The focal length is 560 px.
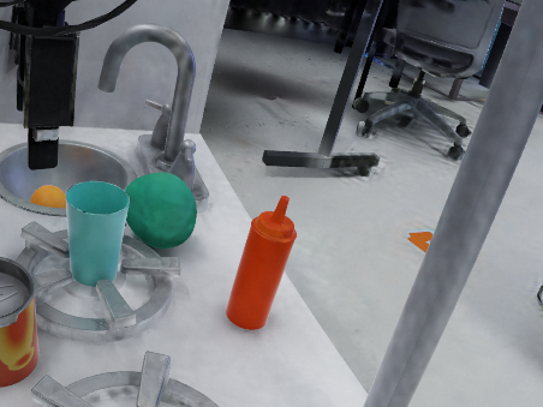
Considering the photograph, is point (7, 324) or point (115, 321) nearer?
point (7, 324)

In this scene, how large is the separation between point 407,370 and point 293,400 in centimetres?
11.7

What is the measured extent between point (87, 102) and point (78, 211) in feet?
1.099

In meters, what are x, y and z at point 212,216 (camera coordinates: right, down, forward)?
(-0.061, 0.014, 0.579)

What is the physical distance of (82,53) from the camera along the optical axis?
0.643 meters

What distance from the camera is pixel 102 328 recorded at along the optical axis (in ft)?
1.271

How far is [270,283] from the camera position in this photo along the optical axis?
418 mm

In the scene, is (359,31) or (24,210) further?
(359,31)

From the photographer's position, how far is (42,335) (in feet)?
1.247

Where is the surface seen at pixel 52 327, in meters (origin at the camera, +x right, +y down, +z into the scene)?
(-0.160, 0.087, 0.381)

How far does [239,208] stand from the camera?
0.607 m

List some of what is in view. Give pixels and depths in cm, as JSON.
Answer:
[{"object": "grey faucet", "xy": [183, 63], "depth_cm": 56.3}, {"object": "teal cup", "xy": [105, 207], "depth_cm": 43.3}, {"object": "red bottle", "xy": [254, 310], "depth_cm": 42.7}]

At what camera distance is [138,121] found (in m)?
0.719

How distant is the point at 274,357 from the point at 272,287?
2.09 inches

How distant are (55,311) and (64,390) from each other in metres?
0.088

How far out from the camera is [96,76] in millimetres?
665

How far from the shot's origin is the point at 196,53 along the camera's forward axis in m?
0.697

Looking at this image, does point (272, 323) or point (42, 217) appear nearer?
point (272, 323)
